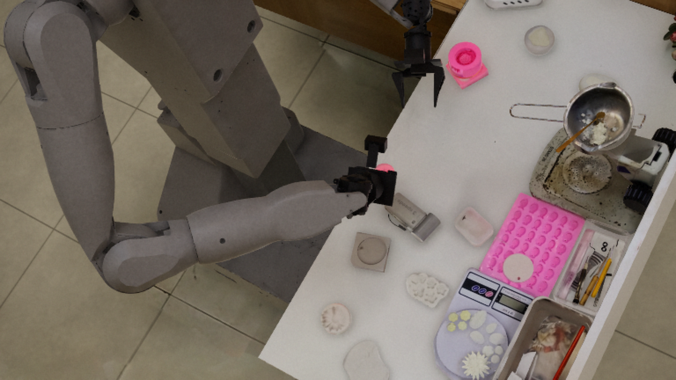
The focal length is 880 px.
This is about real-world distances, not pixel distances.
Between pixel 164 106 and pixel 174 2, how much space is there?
34.19 inches

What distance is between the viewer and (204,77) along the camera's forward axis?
1.63 metres

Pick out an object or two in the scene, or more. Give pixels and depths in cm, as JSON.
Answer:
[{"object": "lavender kitchen scale", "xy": [454, 348], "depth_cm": 177.5}, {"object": "off-white round disc", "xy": [517, 268], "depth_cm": 183.7}, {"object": "clear tool tray", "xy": [573, 264], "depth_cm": 183.1}, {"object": "translucent square mold", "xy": [466, 221], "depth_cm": 189.2}, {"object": "metal pot", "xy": [581, 109], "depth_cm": 171.1}]

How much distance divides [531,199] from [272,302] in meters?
1.00

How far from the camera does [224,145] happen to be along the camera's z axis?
1.97 metres

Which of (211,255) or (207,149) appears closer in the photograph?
(211,255)

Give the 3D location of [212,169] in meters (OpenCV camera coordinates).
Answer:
(-0.346, -0.057, 2.421)

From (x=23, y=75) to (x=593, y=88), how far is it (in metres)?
1.03

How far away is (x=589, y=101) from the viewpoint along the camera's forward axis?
5.596ft

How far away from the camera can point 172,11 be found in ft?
4.79

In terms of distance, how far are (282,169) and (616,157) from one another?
89.2 centimetres

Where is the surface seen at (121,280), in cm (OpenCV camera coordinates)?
(-38.4, 16.0, 155.8)

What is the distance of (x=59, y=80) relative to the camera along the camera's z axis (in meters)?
1.40

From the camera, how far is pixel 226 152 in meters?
2.01

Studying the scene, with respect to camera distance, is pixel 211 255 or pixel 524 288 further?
pixel 524 288

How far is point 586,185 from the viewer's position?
73.77 inches

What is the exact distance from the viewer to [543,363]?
68.80 inches

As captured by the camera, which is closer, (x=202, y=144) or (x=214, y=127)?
(x=214, y=127)
